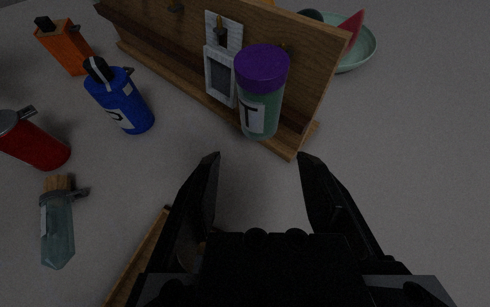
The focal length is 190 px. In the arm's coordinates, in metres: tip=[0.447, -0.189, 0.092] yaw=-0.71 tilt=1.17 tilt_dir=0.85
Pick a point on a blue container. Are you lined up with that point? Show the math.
Blue container: at (128, 102)
Spot straight below the gripper: (253, 201)
Error right in the image ≈ -0.154 m
Error up in the image ≈ 0.106 m
Image right, in the arm's axes = (cos(yaw), sin(yaw)) = (cos(-0.71), sin(-0.71)) = (0.758, -0.652)
Image up, in the arm's axes = (-sin(yaw), cos(yaw)) = (0.652, 0.758)
Move = error right × image right + error up × image up = -0.154 × (0.758, -0.652) + 0.106 × (0.652, 0.758) = (-0.048, 0.181) m
Goal = tip + move = (0.447, -0.189) + (-0.048, 0.181) = (0.399, -0.008) m
Length of the move = √((-0.048)² + 0.181²) = 0.187 m
Lined up (within 0.02 m)? 0.187 ≥ 0.02, so no
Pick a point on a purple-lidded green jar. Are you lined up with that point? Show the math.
Purple-lidded green jar: at (268, 72)
Spot straight below the gripper: (253, 201)
Error right in the image ≈ 0.006 m
Error up in the image ≈ 0.044 m
Image right, in the arm's axes = (cos(yaw), sin(yaw)) = (cos(-0.71), sin(-0.71)) = (0.758, -0.652)
Image up, in the arm's axes = (-sin(yaw), cos(yaw)) = (0.652, 0.758)
Move = error right × image right + error up × image up = 0.006 × (0.758, -0.652) + 0.044 × (0.652, 0.758) = (0.033, 0.029) m
Goal = tip + move = (0.447, -0.189) + (0.033, 0.029) = (0.480, -0.160) m
Length of the move = √(0.033² + 0.029²) = 0.044 m
Lined up (within 0.02 m)? 0.044 ≥ 0.02, so no
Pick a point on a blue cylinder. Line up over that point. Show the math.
Blue cylinder: at (98, 84)
Spot straight below the gripper: (253, 201)
Error right in the image ≈ -0.177 m
Error up in the image ≈ 0.111 m
Image right, in the arm's axes = (cos(yaw), sin(yaw)) = (cos(-0.71), sin(-0.71)) = (0.758, -0.652)
Image up, in the arm's axes = (-sin(yaw), cos(yaw)) = (0.652, 0.758)
Move = error right × image right + error up × image up = -0.177 × (0.758, -0.652) + 0.111 × (0.652, 0.758) = (-0.062, 0.200) m
Goal = tip + move = (0.447, -0.189) + (-0.062, 0.200) = (0.385, 0.011) m
Length of the move = √((-0.062)² + 0.200²) = 0.209 m
Lined up before moving (within 0.02 m)? 0.209 ≥ 0.02, so no
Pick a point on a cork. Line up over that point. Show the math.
Cork: at (53, 180)
Spot straight below the gripper: (253, 201)
Error right in the image ≈ -0.229 m
Error up in the image ≈ 0.016 m
Image right, in the arm's axes = (cos(yaw), sin(yaw)) = (cos(-0.71), sin(-0.71)) = (0.758, -0.652)
Image up, in the arm's axes = (-sin(yaw), cos(yaw)) = (0.652, 0.758)
Move = error right × image right + error up × image up = -0.229 × (0.758, -0.652) + 0.016 × (0.652, 0.758) = (-0.163, 0.161) m
Goal = tip + move = (0.447, -0.189) + (-0.163, 0.161) = (0.284, -0.028) m
Length of the move = √((-0.163)² + 0.161²) = 0.229 m
Lined up before moving (within 0.02 m)? 0.229 ≥ 0.02, so no
